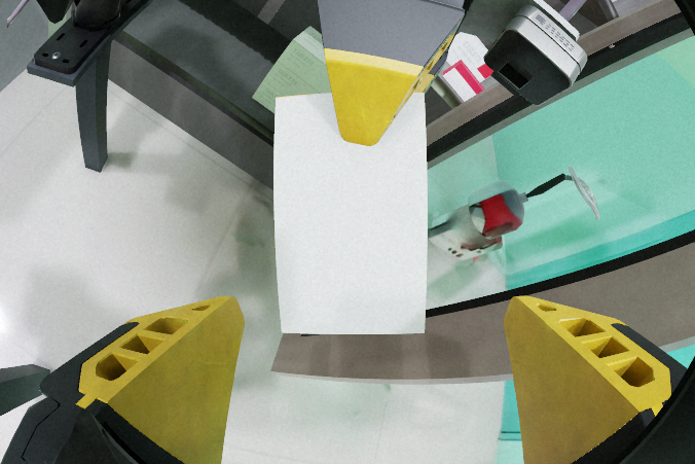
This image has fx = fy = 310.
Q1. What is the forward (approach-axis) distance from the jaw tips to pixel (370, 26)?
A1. 5.1 cm

